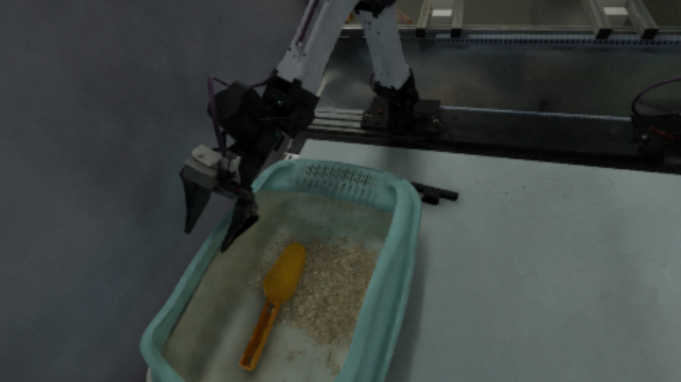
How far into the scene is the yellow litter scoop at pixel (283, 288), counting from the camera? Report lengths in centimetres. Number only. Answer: 59.9
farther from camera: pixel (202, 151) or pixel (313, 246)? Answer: pixel (313, 246)
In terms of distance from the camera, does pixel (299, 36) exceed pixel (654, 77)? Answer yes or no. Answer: no
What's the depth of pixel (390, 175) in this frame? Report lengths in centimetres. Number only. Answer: 66.0
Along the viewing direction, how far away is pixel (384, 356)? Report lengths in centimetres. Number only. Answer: 45.7
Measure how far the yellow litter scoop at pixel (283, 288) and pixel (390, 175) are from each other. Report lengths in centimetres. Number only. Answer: 28.3
